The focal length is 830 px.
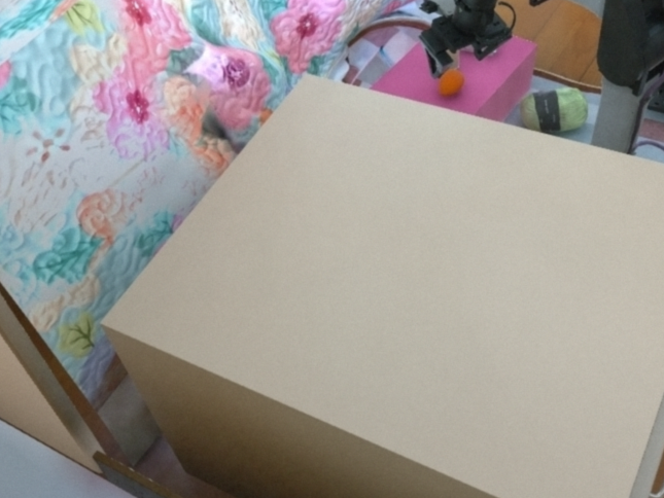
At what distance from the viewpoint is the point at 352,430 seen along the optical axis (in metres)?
0.783

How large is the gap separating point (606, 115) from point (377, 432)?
0.595m

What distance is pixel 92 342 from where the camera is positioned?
1041mm

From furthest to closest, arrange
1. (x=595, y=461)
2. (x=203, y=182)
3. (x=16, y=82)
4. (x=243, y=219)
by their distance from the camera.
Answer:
(x=203, y=182) > (x=243, y=219) > (x=16, y=82) > (x=595, y=461)

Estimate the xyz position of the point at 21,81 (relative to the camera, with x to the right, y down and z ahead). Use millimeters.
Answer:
(-331, -178, 880)

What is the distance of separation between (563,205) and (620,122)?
0.250m

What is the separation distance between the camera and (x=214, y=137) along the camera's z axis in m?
1.118

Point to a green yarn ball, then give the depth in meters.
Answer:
[542, 116], 1.520 meters

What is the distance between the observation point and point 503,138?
1015 millimetres

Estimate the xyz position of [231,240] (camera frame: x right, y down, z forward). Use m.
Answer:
(-0.117, -0.010, 0.959)

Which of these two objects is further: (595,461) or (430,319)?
(430,319)

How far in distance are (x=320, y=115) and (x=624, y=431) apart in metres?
0.552

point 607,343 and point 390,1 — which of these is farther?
point 390,1

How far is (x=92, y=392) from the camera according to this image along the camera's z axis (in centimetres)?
106.2

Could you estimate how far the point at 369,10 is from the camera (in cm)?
153.7

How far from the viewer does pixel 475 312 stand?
854 mm

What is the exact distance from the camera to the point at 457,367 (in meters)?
0.814

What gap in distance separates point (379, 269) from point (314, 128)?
25.2 centimetres
